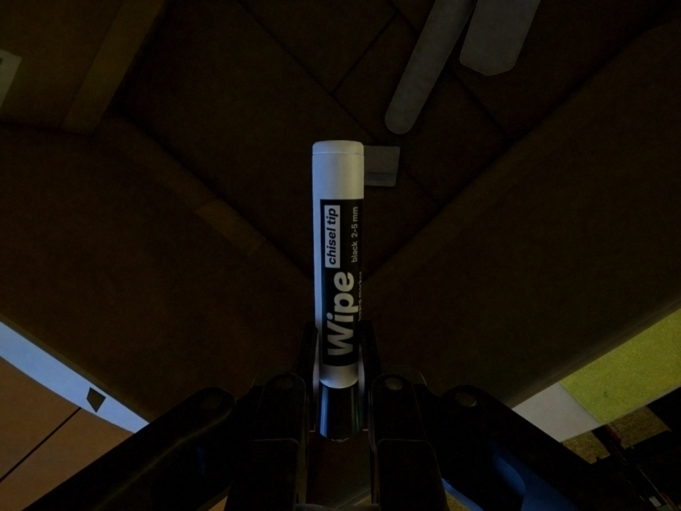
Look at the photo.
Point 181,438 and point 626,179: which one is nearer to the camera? point 181,438
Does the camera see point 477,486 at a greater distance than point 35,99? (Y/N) N
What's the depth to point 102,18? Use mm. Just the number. 222
